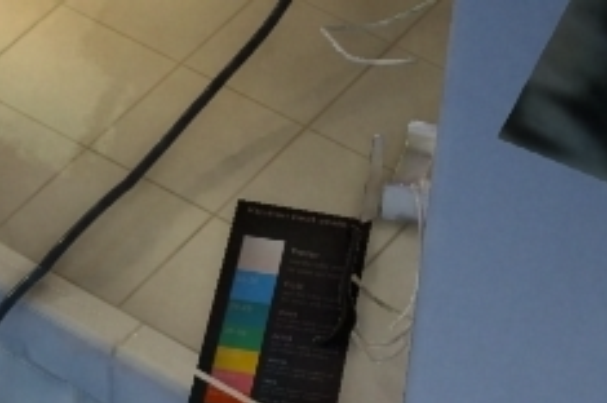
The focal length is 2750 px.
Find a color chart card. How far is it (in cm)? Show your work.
Position in the image: (257, 339)
Opposite edges: (212, 306), (332, 329)
Span in pixels = √((332 - 212)² + (329 - 306)²) = 122 px
Real span ≈ 8.4 cm
Depth = focal length · real span / span in pixels = 2750 · 8.4 / 122 = 189.3 cm
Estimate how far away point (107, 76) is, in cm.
202.4
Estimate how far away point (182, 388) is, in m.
1.831
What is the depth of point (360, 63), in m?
2.035
